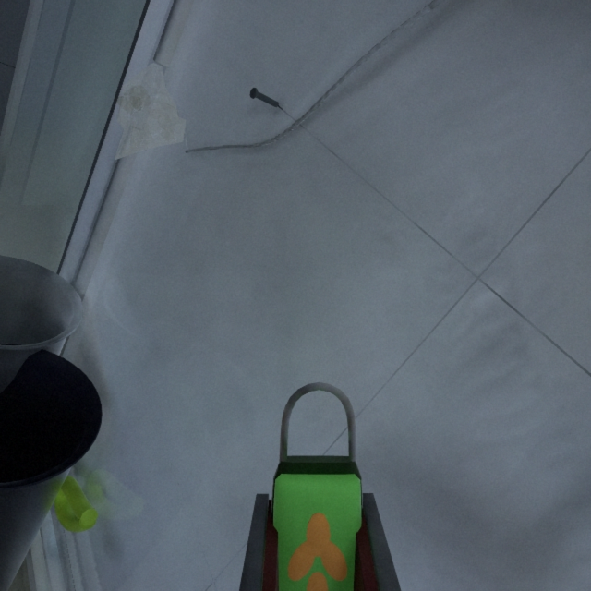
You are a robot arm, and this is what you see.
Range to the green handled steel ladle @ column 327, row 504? Around 4.3 inches.
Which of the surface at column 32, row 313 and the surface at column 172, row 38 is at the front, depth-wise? The surface at column 172, row 38.
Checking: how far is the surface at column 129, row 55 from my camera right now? 29.4 inches or so.
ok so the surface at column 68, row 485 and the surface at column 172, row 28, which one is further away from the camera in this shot The surface at column 68, row 485 is the more distant one.
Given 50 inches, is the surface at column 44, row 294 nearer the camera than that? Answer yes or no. yes
